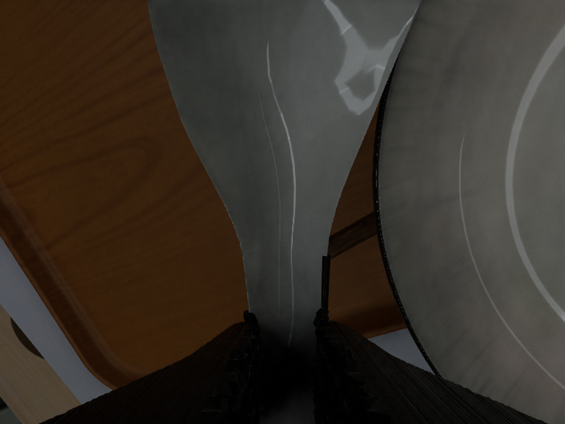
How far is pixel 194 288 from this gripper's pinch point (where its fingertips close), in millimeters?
183

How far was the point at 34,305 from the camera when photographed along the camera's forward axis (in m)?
0.333

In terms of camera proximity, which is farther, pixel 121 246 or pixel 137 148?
pixel 121 246

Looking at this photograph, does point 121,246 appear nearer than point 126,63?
No

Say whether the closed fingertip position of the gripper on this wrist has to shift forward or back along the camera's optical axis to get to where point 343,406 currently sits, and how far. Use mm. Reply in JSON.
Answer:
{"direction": "back", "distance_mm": 41}

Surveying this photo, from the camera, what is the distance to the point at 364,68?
0.090 m

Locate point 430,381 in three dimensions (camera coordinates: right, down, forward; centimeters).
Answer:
(1.7, 1.9, 6.1)

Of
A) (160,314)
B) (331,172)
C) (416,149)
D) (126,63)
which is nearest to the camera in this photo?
(331,172)

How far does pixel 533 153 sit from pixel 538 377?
5.9 centimetres

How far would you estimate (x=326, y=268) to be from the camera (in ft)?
0.314

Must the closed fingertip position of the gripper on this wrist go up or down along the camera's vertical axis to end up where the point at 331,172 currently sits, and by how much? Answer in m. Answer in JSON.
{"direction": "up", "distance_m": 0.034}

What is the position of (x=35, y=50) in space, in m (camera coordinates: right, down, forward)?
(-0.120, -0.079, 0.263)

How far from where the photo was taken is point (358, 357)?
0.239 feet

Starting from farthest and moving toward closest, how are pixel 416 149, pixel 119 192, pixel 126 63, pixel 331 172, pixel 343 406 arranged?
pixel 119 192
pixel 126 63
pixel 416 149
pixel 331 172
pixel 343 406

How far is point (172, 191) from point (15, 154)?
3.77 inches

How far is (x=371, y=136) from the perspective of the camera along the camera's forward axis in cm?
22.5

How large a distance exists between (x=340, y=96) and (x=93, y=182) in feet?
0.711

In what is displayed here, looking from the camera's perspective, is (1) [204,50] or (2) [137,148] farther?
(2) [137,148]

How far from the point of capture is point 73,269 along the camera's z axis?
1.011 feet

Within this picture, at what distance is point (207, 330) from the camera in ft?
0.957

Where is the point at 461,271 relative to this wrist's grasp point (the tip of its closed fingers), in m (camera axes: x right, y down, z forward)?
(0.045, -0.012, 0.030)

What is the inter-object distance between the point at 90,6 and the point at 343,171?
20.0cm

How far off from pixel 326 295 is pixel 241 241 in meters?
0.019

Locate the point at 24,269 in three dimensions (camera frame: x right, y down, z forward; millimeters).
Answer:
(-146, 33, 306)

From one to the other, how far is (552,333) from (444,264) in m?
0.035

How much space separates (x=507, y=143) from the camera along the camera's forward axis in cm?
13.0

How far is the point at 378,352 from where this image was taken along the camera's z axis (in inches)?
2.93
